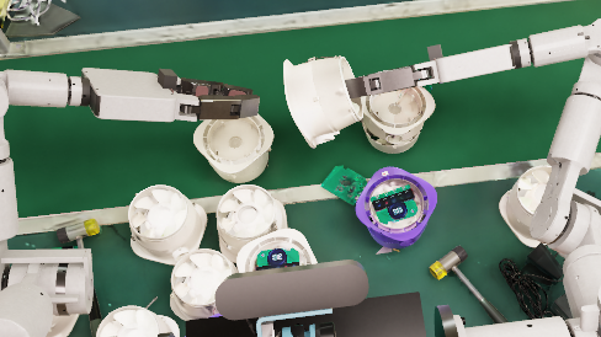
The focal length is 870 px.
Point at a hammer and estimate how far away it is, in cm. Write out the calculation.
Position in the image: (83, 226)
Edge pixels: (59, 242), (99, 230)
Apparent span = √((99 − 59)² + (242 − 230)²) = 42 px
True span ≈ 8.0 cm
Distance = focal length × true span ÷ apparent span = 870 × 8.0 ÷ 42 = 165.7 cm
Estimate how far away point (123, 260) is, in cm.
173.7
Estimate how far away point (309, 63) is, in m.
1.494
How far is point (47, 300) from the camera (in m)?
1.300
